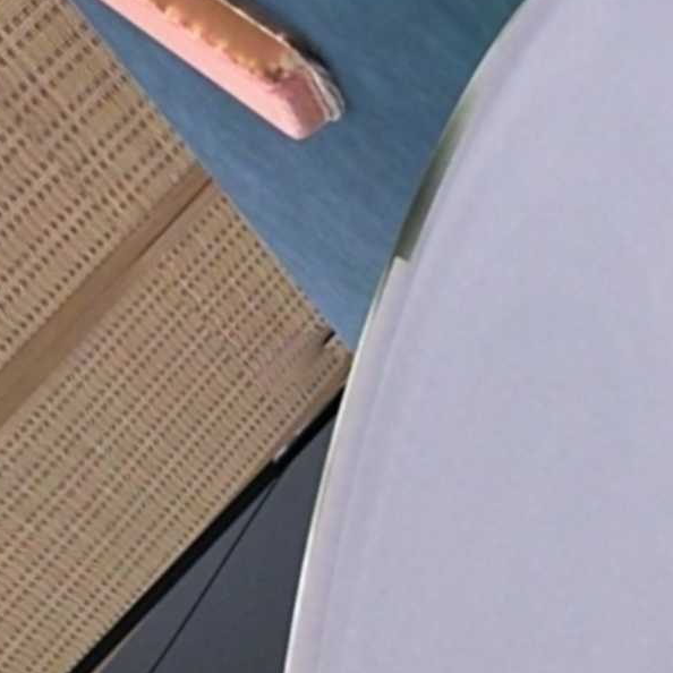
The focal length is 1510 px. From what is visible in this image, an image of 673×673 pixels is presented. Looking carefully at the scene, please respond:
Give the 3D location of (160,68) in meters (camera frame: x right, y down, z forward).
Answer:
(-0.098, -0.149, 0.840)

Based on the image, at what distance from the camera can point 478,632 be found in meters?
0.215

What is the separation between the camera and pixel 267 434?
2.088 m

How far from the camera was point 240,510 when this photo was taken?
1744mm

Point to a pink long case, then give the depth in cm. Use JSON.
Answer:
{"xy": [280, 71], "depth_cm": 58.8}

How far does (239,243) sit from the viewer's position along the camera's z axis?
1.842m

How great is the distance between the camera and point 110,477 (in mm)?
1907

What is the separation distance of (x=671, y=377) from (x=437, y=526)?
0.102m

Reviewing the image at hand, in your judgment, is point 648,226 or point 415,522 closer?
point 415,522

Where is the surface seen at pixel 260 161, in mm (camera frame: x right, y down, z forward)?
(-42, -97, 839)

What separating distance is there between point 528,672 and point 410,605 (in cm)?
5.0

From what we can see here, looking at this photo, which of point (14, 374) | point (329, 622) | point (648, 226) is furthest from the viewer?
point (14, 374)

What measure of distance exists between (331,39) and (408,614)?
401mm

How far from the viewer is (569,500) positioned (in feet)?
0.806

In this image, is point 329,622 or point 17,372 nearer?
point 329,622

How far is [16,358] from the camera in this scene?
1.679 m

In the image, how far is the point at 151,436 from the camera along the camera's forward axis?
6.307 feet

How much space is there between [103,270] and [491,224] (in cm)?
152.7
